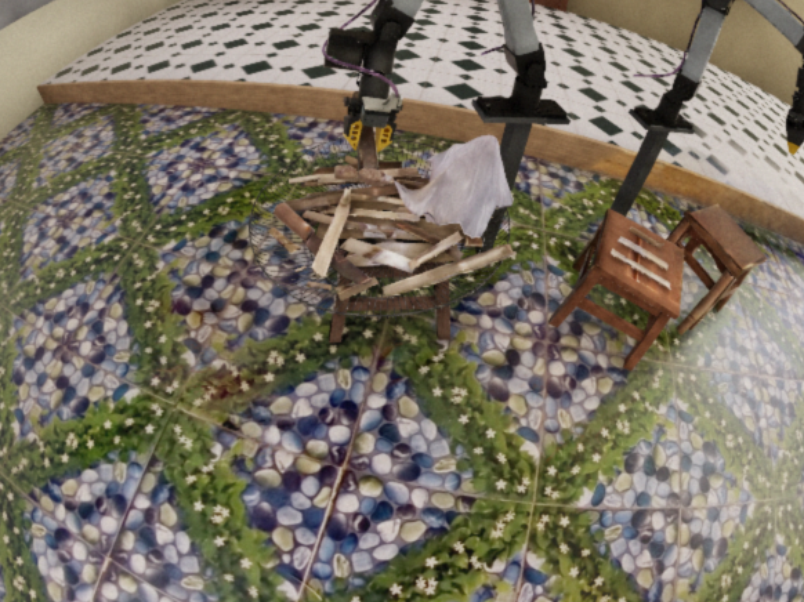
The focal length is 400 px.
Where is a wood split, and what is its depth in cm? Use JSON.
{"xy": [416, 280], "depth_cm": 69.3}
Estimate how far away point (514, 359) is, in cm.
89.9
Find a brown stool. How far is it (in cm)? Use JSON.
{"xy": [652, 293], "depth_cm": 72.7}
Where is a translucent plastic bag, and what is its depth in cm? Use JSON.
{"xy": [457, 180], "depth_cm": 74.1}
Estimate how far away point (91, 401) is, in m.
0.772
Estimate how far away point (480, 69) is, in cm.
168.6
